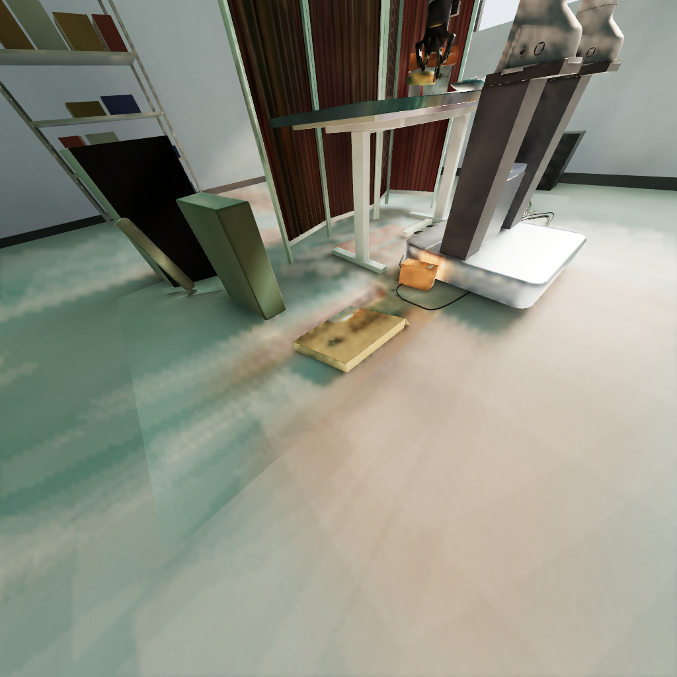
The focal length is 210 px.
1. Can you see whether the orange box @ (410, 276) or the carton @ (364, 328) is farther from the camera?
That's the orange box.
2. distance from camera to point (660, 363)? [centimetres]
Roughly 74.2cm.
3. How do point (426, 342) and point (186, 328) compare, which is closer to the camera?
Point (426, 342).
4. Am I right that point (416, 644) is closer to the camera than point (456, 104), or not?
Yes
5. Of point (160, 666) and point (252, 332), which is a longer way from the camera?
Point (252, 332) sits farther back.
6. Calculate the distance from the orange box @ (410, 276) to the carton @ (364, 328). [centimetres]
My estimate is 48.1cm.
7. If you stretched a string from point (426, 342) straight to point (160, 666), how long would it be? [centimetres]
About 107.7cm, straight-line.
